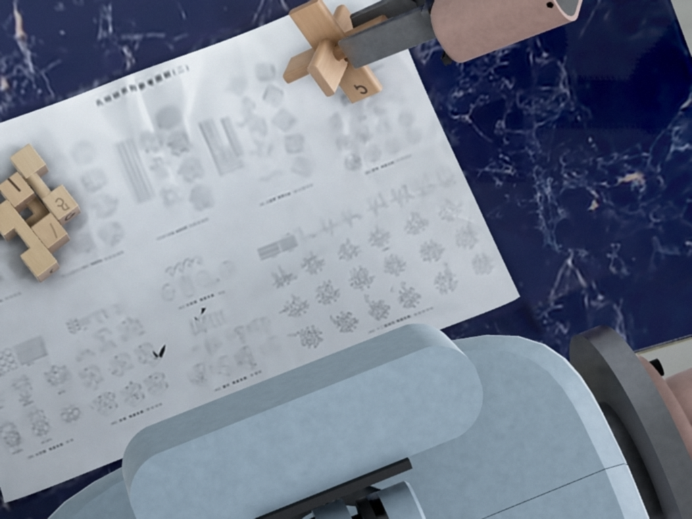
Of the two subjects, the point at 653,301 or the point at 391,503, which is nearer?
the point at 391,503

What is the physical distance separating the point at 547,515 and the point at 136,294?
26.43 inches

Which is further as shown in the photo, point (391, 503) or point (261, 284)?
point (261, 284)

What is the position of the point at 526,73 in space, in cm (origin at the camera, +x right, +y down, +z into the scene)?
(14.4, -14.8, 168.5)

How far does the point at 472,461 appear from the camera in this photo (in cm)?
103.1

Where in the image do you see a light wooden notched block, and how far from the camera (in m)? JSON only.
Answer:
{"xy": [321, 63], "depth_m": 1.603}

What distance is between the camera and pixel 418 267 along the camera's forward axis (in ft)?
5.384

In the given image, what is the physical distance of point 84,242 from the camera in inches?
64.77

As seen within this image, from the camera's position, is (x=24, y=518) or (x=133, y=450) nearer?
(x=133, y=450)

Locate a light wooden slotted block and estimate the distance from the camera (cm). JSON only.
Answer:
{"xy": [316, 13], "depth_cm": 161.4}

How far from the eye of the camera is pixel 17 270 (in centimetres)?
163.9

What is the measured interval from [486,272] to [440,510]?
629mm

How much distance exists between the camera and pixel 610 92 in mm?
1681

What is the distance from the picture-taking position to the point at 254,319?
1.629 m

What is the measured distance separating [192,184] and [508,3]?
31.5 centimetres

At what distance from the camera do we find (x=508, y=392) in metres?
1.040

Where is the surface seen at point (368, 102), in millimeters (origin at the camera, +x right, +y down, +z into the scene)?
(18, -125, 1675)

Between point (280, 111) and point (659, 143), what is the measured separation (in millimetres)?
301

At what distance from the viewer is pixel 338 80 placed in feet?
5.301
